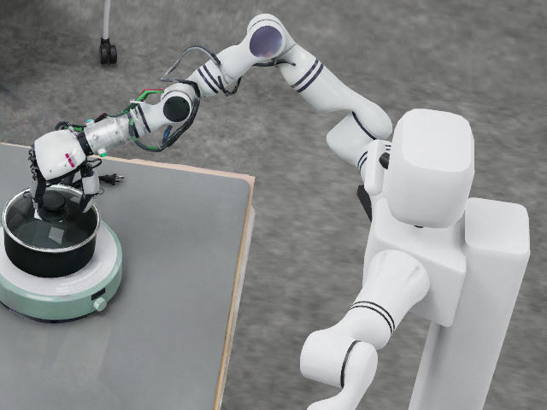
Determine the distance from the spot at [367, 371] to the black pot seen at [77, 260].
About 0.80 m.
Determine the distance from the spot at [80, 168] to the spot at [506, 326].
About 0.84 m.
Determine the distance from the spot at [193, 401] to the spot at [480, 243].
About 0.67 m.
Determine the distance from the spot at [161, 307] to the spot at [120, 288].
About 0.10 m.
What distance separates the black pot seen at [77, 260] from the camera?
About 3.15 m.
